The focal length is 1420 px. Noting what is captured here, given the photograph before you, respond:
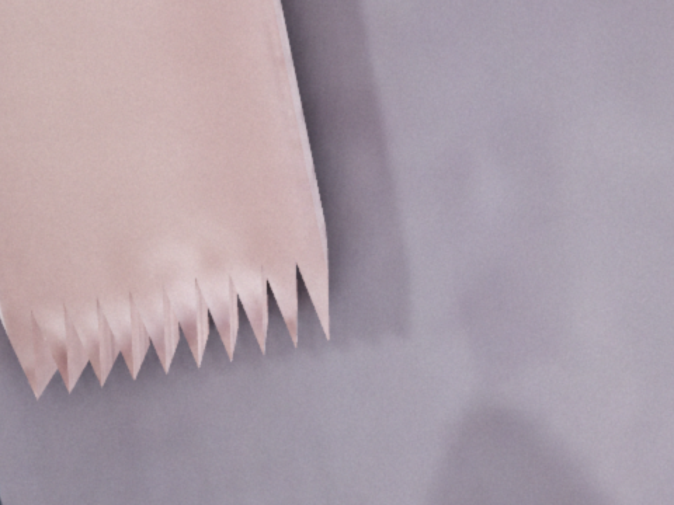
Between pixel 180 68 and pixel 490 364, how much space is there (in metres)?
0.06

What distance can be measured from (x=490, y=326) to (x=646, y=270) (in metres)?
0.02

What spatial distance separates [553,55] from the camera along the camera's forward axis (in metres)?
0.18

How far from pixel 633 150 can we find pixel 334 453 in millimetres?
56

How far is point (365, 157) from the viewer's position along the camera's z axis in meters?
0.18

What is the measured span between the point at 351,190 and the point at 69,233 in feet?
0.12

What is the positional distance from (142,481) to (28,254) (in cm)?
4.0

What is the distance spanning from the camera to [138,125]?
16.2 cm

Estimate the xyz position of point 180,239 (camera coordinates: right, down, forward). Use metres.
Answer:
(-0.018, -0.002, 0.165)

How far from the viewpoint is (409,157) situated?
181 mm

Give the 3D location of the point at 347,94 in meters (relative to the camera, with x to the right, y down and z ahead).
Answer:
(0.001, -0.020, 0.180)

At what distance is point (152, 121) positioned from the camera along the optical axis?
162 millimetres

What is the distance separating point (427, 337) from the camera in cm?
18.6

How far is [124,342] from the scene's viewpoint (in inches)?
6.57

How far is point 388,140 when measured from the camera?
0.594 ft

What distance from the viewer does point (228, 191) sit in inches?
6.44

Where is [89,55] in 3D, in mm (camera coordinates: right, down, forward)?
(-28, -22, 161)
